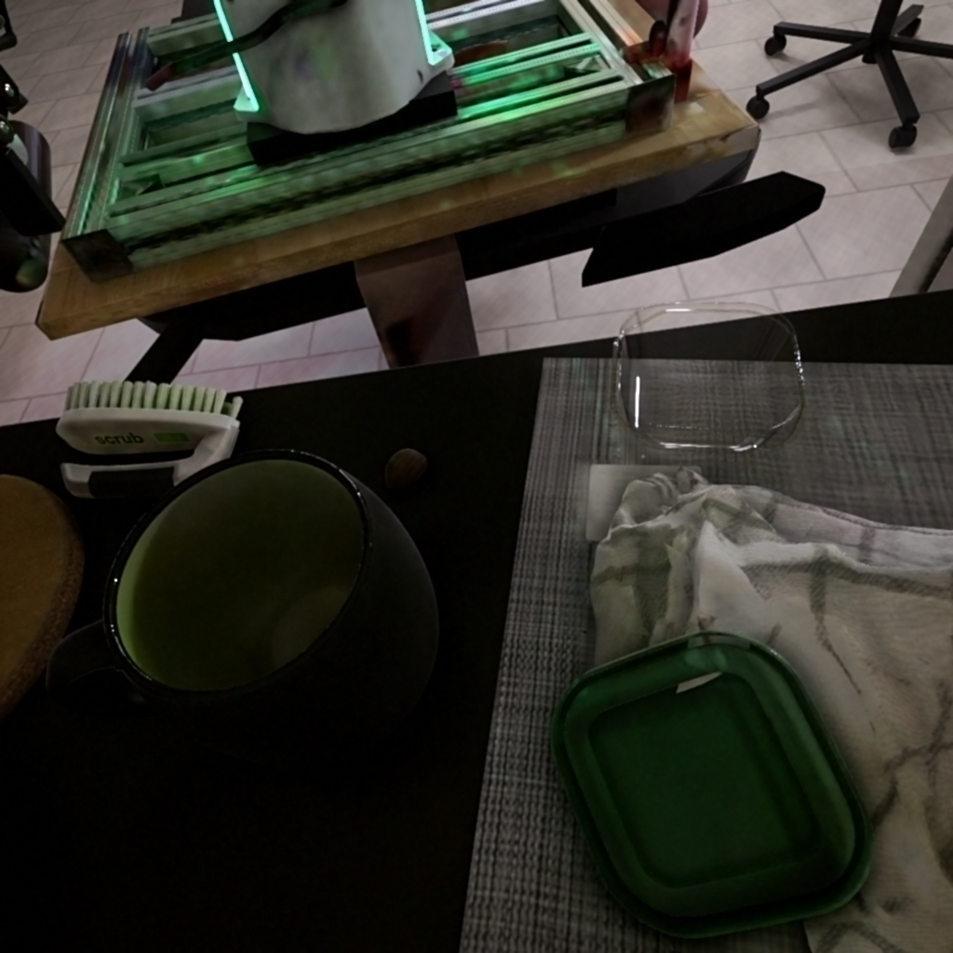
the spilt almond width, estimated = 0.022 metres
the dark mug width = 0.112 metres
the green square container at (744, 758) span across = 0.091 metres
